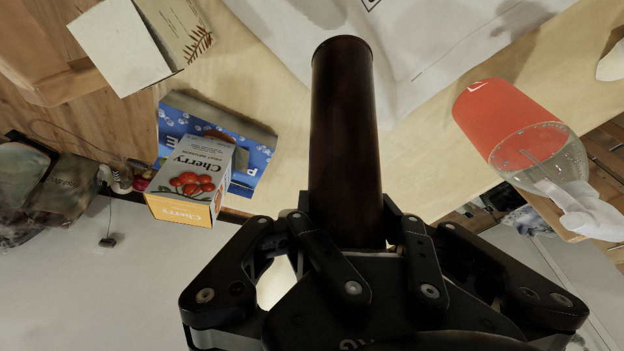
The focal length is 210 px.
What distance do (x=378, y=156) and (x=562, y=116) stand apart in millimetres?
467

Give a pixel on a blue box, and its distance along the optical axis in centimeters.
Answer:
[175, 112], 34.7 centimeters

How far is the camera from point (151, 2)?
21.3cm

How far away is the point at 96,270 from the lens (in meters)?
1.401

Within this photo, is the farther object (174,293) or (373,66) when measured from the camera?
(174,293)

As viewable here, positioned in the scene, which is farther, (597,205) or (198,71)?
(198,71)

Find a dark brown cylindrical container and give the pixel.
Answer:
(333,98)

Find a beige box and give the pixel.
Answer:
(126, 33)

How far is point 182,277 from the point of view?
5.090 ft

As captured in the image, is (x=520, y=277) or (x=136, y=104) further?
(x=136, y=104)

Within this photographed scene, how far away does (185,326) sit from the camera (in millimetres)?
72

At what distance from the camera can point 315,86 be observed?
175 mm

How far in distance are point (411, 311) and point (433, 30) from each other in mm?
318

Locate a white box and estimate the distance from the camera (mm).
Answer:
(199, 161), 341 mm

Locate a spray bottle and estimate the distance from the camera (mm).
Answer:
(493,117), 289 mm

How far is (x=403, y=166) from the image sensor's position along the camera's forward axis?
18.92 inches

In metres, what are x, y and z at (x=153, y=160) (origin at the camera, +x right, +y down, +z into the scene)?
(-1.122, -0.108, 1.535)

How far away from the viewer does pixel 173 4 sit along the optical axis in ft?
0.788

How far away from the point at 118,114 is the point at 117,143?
0.869 feet

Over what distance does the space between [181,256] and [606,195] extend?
2.099 meters

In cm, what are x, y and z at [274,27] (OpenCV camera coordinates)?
(-4.5, -18.1, 26.8)

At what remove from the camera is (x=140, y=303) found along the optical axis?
138.0 centimetres
